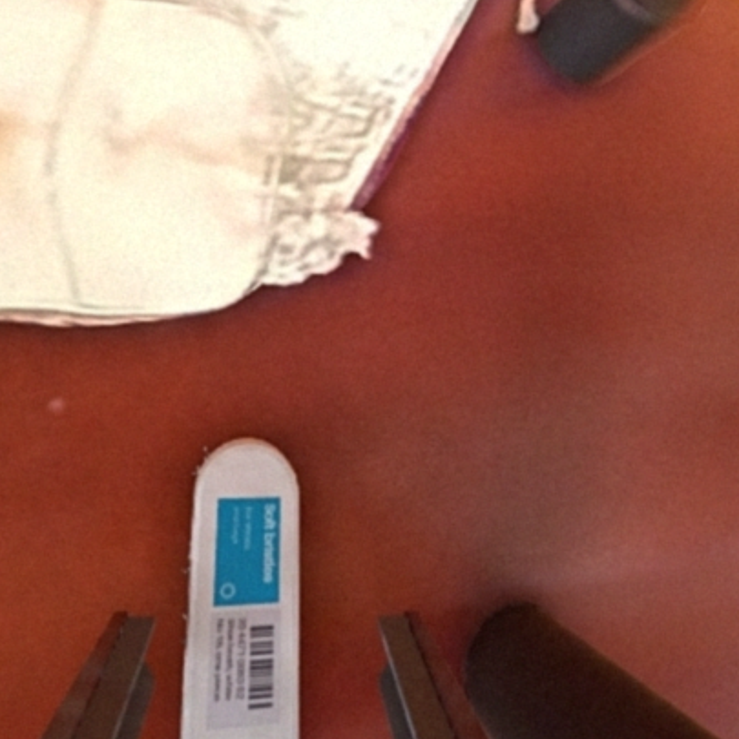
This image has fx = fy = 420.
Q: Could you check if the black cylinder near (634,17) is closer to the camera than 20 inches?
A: yes
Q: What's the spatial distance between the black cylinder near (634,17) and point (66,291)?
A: 10.8 inches
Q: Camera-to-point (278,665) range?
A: 6.0 inches
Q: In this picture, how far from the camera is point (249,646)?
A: 5.9 inches
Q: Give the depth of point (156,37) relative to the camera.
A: 4.7 inches
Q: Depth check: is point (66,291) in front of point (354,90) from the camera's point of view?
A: yes
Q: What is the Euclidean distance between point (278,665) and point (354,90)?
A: 8.5 inches
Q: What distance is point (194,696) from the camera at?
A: 5.7 inches
